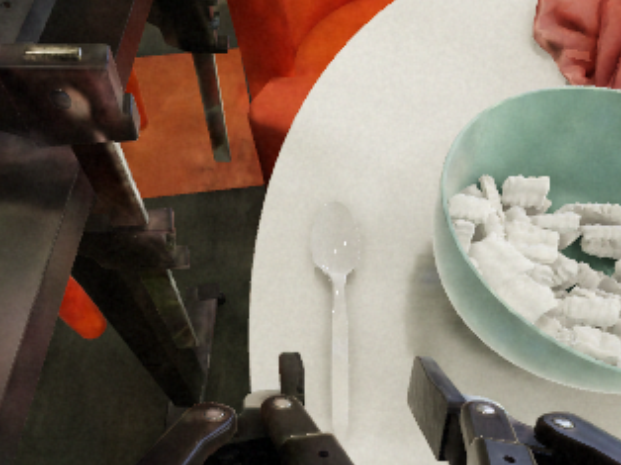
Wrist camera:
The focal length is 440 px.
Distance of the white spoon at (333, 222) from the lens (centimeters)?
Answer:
roughly 28.6 cm
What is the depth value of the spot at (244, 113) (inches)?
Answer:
roughly 58.5 in
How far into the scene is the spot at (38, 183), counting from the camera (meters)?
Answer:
roughly 0.192 m
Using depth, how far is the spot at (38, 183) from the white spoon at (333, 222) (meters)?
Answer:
roughly 0.162 m
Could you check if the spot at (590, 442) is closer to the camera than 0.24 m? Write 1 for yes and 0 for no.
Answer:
1
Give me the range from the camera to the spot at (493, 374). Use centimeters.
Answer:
roughly 23.8 cm
